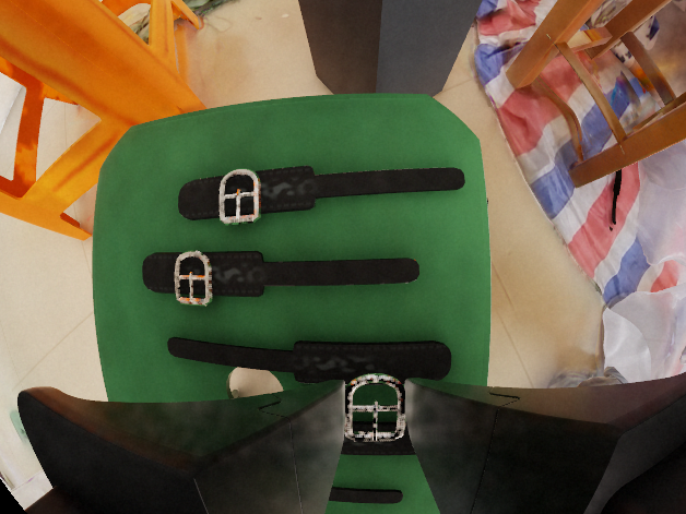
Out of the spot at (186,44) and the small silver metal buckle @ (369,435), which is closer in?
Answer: small silver metal buckle @ (369,435)
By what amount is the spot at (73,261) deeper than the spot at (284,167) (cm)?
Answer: 31.1
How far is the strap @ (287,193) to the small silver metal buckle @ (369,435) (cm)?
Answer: 9.4
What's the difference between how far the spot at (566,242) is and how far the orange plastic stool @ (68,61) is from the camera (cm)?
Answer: 22.5
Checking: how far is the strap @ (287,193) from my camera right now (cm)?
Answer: 11.8
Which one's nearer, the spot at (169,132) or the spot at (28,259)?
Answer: spot at (169,132)
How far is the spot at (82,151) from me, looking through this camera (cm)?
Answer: 25.3
